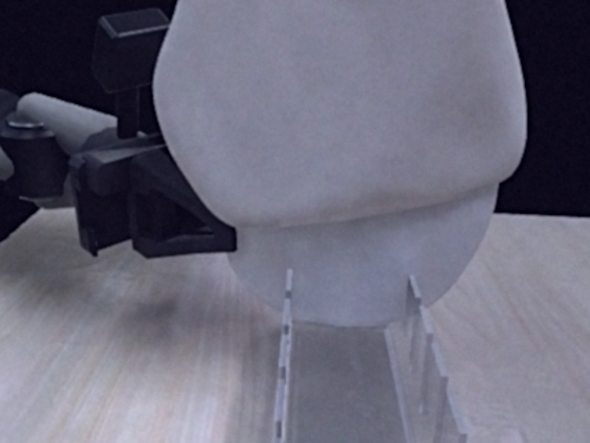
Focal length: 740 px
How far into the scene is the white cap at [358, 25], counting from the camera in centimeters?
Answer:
36.8
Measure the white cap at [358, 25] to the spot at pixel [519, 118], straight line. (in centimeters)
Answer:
10.6
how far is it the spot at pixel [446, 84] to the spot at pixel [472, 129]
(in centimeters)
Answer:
3.0
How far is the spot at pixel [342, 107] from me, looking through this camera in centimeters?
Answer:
37.0
